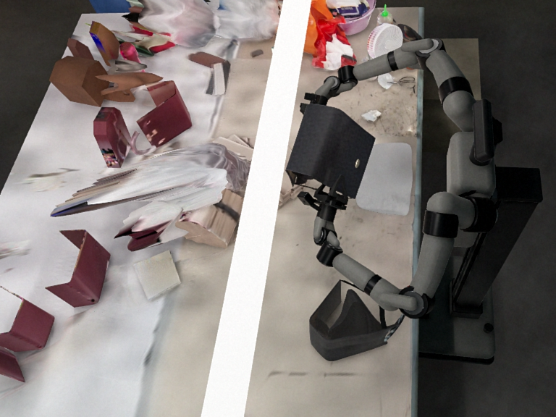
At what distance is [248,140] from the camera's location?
232.1 centimetres

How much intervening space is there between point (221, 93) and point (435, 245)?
4.797 feet

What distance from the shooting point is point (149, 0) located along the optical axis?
2.55 meters

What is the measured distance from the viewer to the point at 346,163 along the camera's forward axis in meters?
1.64

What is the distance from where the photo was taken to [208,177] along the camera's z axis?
6.282 feet

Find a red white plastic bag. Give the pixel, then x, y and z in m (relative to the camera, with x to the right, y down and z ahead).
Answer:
[325, 27], at (0.222, -0.849, 2.449)

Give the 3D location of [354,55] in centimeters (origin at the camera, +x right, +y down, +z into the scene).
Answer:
(35.7, -71.6, 244.5)

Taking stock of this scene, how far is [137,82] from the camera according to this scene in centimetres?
233.8

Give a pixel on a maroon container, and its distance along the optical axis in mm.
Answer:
(171, 100), 2236 mm

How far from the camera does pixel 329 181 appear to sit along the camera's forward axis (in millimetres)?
1613

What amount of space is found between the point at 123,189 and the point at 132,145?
1.282 feet

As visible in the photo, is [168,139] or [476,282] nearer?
[476,282]

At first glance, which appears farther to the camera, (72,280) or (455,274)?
(455,274)

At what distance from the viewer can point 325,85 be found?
175.4cm

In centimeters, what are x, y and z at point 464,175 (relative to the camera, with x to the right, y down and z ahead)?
(50.2, -8.9, 140.9)

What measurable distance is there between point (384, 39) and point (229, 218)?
1.04 meters

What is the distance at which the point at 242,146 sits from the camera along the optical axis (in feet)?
7.52

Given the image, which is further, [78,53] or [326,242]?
[78,53]

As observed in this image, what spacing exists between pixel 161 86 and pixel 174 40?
0.47 metres
